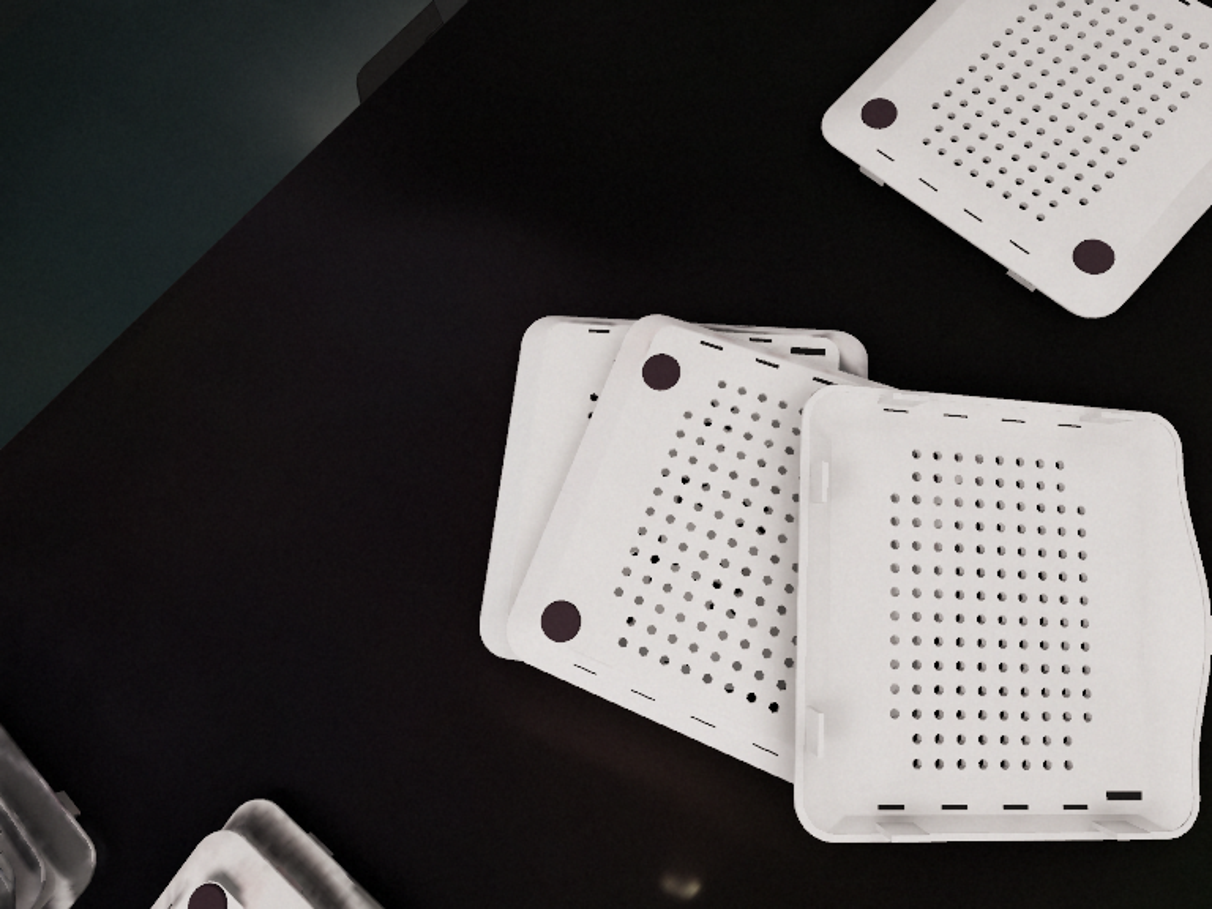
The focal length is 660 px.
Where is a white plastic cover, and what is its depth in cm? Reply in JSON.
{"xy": [1135, 718], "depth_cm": 16.2}
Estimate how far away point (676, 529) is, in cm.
17.0
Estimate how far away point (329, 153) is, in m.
0.238
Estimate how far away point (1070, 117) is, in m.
0.192
